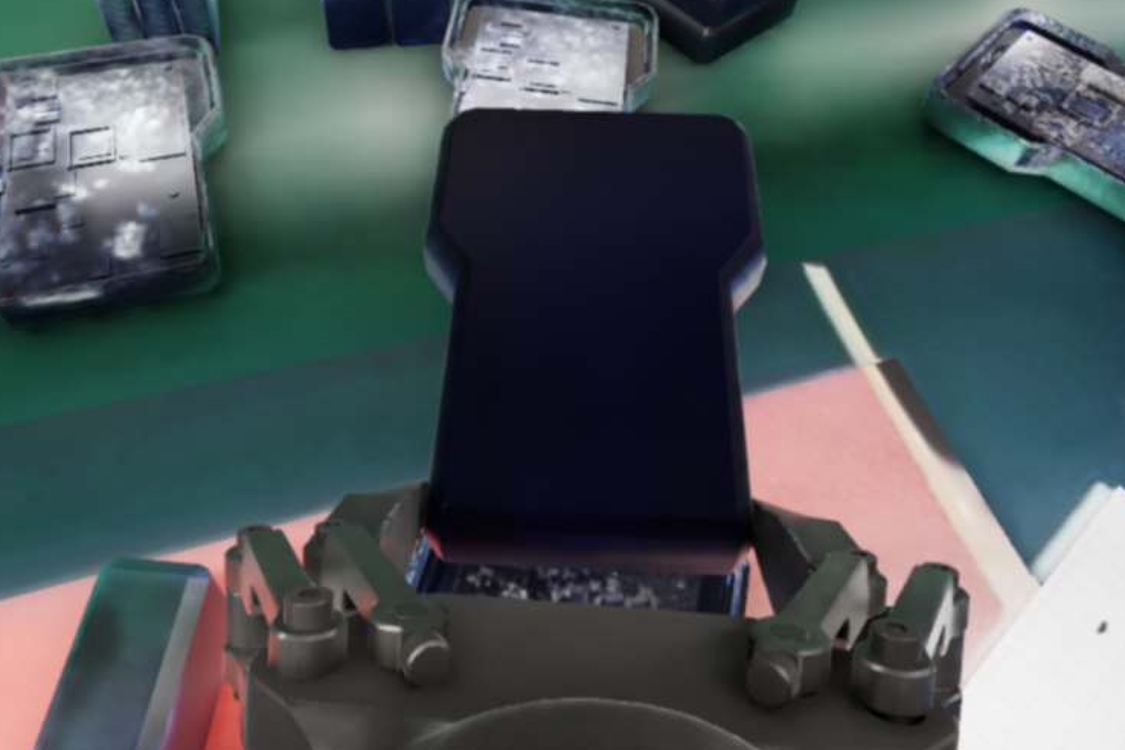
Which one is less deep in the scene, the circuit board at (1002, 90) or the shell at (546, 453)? shell
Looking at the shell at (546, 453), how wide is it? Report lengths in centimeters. 7.7
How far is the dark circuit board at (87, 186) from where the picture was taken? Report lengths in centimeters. 37.6
